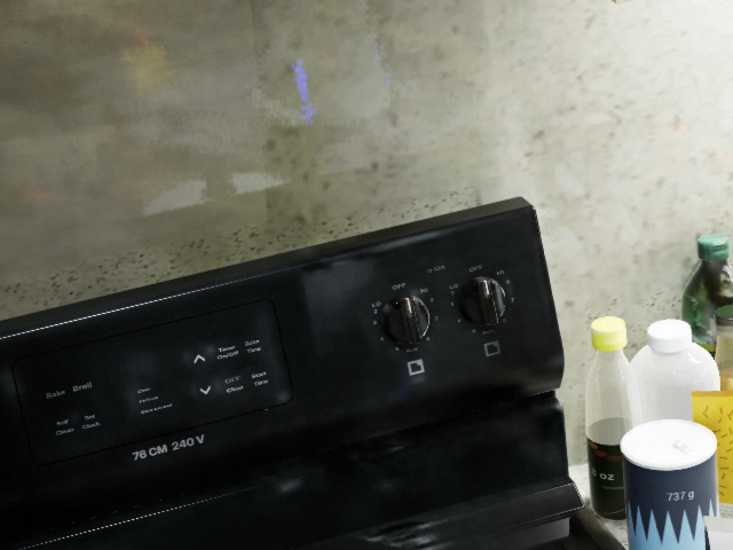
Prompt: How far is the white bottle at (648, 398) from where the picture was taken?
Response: 7.0 ft

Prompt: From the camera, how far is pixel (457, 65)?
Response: 7.0 ft

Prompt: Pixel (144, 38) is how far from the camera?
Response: 6.7 ft

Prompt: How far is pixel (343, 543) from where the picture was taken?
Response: 7.0 ft

